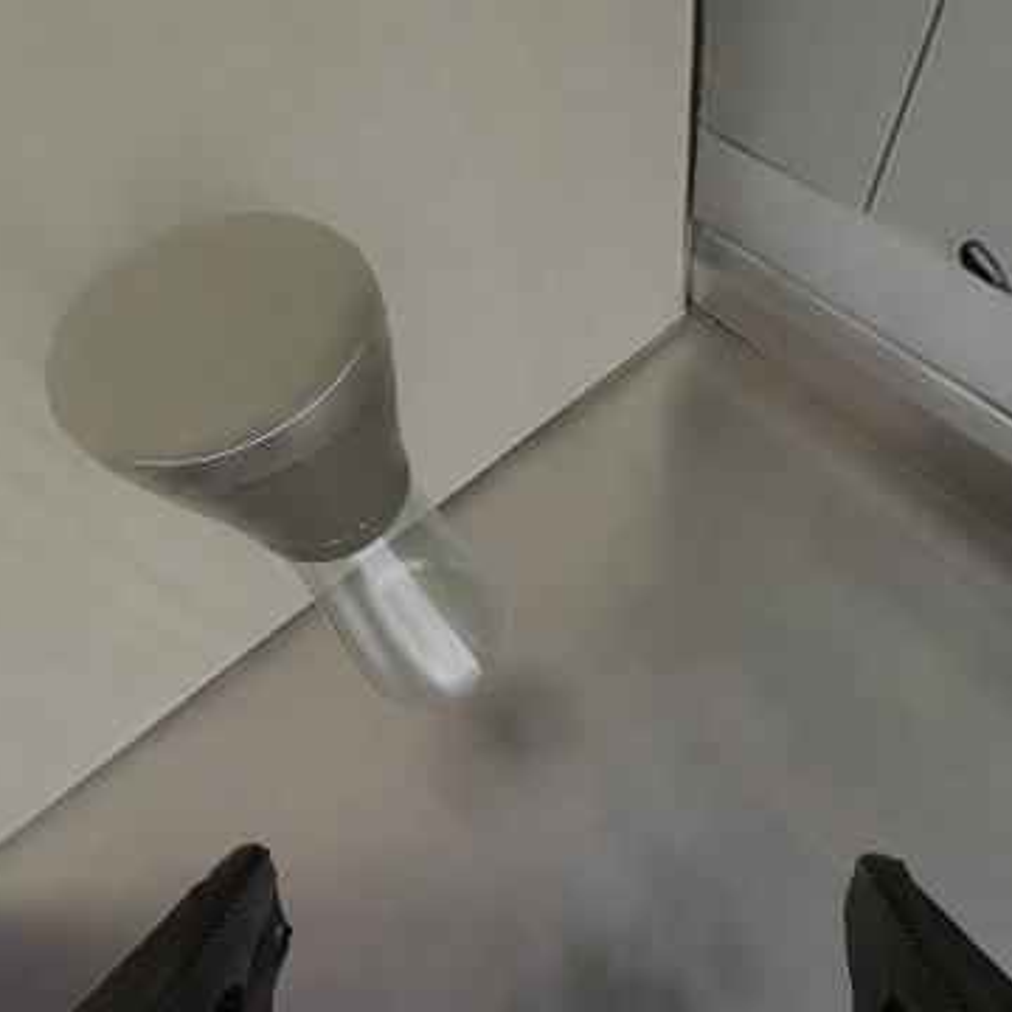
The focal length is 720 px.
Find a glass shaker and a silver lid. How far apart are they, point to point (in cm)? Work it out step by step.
Glass shaker: pixel (439, 594), depth ≈ 22.4 cm
Silver lid: pixel (260, 364), depth ≈ 12.9 cm
Difference across the image ≈ 5.5 cm
Depth difference = 22.4 - 12.9 = 9.5 cm
Distance = √(difference across the image² + depth difference²) = √(5.5² + 9.5²) = 11.0 cm
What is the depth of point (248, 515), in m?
0.144
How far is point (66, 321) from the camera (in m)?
0.139
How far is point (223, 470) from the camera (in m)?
0.124
